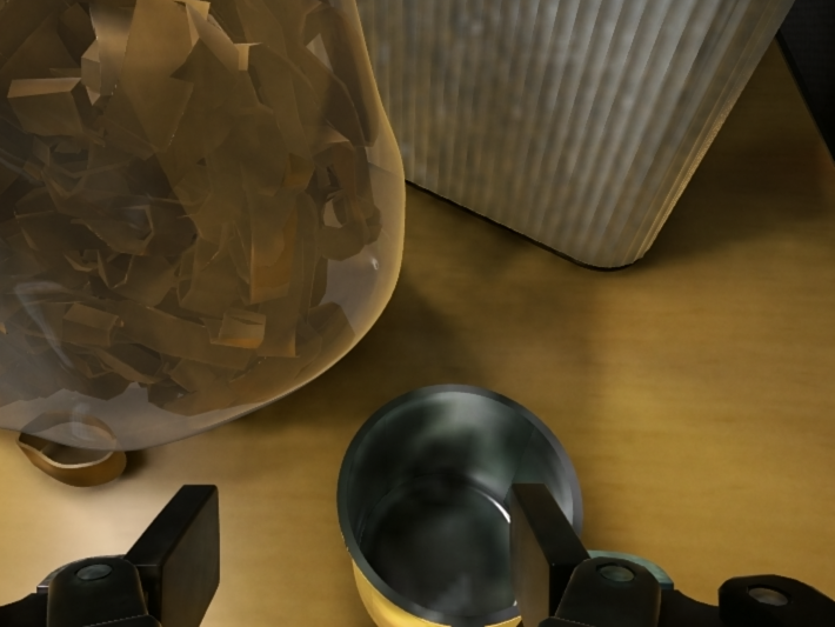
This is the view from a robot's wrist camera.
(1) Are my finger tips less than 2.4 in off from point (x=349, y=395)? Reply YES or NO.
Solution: NO
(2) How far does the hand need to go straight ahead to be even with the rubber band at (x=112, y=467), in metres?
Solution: Estimated 0.089 m.
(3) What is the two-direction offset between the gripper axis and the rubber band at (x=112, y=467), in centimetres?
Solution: The sideways and vertical offset from the gripper's axis to the rubber band at (x=112, y=467) is 8.7 cm to the left and 1.8 cm down.
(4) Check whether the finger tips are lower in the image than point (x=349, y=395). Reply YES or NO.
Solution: YES.
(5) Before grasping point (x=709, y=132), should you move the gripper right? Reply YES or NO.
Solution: YES
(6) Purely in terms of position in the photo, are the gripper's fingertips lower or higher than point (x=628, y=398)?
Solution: In the photo, the gripper's fingertips appear lower than point (x=628, y=398).
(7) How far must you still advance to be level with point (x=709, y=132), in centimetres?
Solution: 10.4 cm more.
